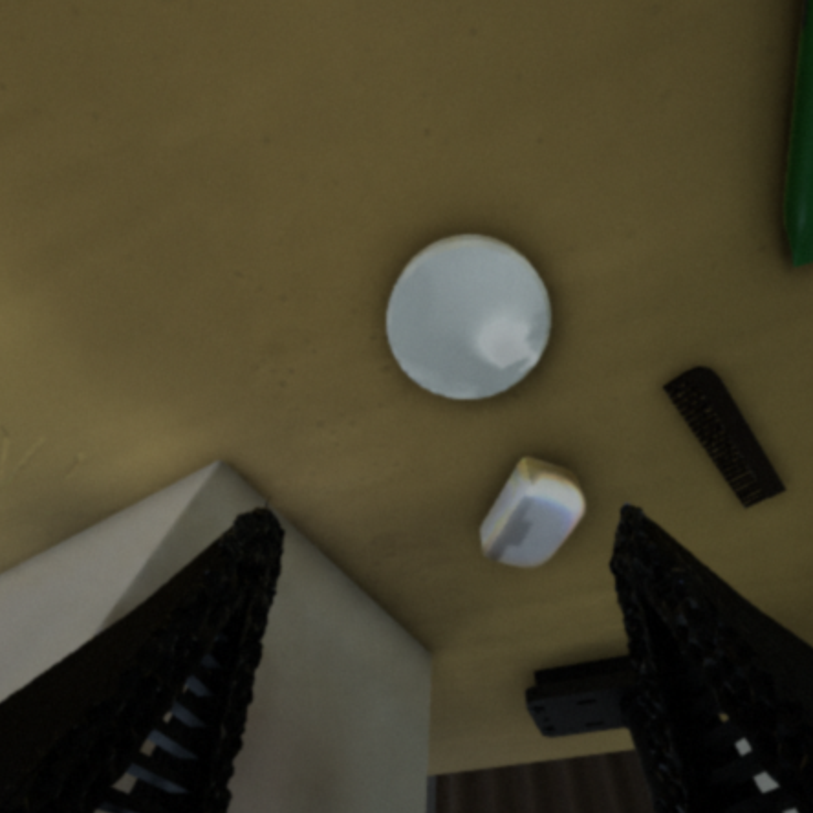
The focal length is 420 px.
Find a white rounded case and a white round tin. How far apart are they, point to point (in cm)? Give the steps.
White rounded case: at (526, 537), depth ≈ 21.2 cm
White round tin: at (460, 323), depth ≈ 16.0 cm
Gap in the image plane ≈ 10.2 cm
Depth gap = 21.2 - 16.0 = 5.2 cm
Straight-line distance = √(gap in the image plane² + depth gap²) = √(10.2² + 5.2²) = 11.4 cm
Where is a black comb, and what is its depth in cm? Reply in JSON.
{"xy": [740, 436], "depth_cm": 20.3}
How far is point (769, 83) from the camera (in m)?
0.133
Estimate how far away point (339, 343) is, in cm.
18.2
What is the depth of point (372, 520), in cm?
24.2
